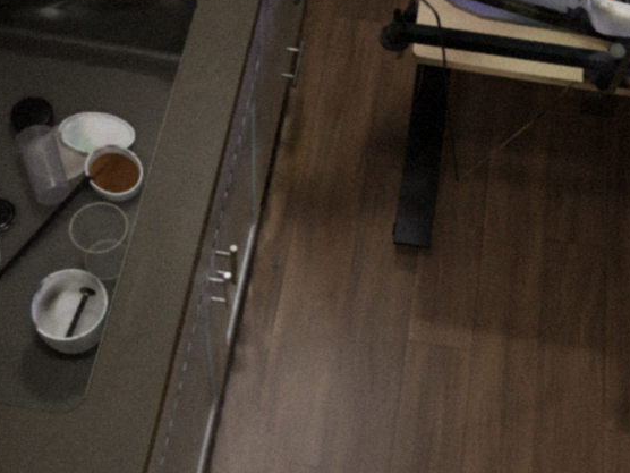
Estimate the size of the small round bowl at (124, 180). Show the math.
Real size ≈ 9.1 cm
Edges: (86, 172), (142, 172)
Size in the image = 142 - 86 = 56 px
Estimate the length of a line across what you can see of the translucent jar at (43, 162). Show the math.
Real size ≈ 13.3 cm
Edges: (31, 126), (57, 203)
Size in the image = √((57 - 31)² + (203 - 126)²) = 81 px
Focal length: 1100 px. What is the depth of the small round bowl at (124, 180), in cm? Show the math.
Distance from the camera = focal length × real size / size in the image = 1100 × 9.1 / 56 = 178.8 cm
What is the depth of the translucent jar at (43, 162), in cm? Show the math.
Distance from the camera = focal length × real size / size in the image = 1100 × 13.3 / 81 = 180.6 cm
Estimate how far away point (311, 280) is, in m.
2.56
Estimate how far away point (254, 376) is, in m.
2.43
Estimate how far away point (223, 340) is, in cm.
217.2
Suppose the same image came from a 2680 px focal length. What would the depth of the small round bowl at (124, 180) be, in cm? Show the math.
Distance from the camera = focal length × real size / size in the image = 2680 × 9.1 / 56 = 435.5 cm
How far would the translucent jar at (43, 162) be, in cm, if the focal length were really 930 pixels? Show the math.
Distance from the camera = focal length × real size / size in the image = 930 × 13.3 / 81 = 152.7 cm
